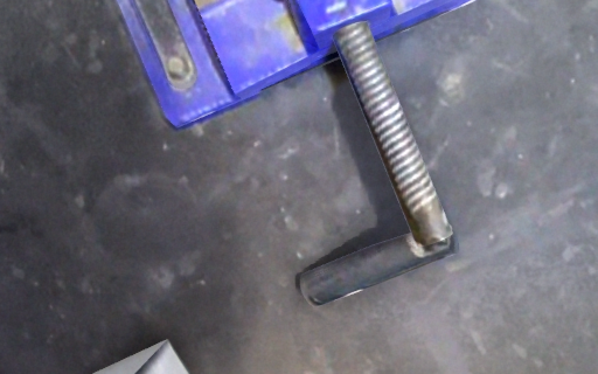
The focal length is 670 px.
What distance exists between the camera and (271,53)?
0.816 feet

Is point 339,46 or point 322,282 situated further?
point 322,282

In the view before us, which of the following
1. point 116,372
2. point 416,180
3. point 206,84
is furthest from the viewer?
point 206,84

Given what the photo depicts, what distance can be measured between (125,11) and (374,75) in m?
0.111

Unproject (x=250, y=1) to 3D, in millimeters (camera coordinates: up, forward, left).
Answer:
(69, 249, 18)

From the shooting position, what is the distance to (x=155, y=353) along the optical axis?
260 mm

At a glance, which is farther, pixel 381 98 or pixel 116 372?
pixel 116 372

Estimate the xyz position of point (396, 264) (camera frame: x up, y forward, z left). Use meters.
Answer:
(-0.028, 0.246, -0.036)

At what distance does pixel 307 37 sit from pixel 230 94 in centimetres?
4.2

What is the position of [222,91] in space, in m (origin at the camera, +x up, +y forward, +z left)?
(0.039, 0.274, 0.031)

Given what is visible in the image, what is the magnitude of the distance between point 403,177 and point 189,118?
0.310ft

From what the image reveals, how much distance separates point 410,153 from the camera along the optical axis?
0.233 meters

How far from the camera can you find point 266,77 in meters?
0.250

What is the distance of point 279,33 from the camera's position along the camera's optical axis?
0.817 feet

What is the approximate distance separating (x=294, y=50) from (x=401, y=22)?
4.7 cm

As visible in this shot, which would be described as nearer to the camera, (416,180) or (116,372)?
(416,180)

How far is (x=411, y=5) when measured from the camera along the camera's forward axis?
0.247m

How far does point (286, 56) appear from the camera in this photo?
24.9cm

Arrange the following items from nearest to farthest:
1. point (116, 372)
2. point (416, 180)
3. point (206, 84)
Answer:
point (416, 180)
point (116, 372)
point (206, 84)

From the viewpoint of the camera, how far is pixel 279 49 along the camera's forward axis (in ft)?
0.816

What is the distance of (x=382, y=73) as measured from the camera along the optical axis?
0.235 metres

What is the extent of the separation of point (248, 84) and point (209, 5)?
3.3cm

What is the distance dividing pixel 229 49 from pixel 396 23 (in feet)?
0.218
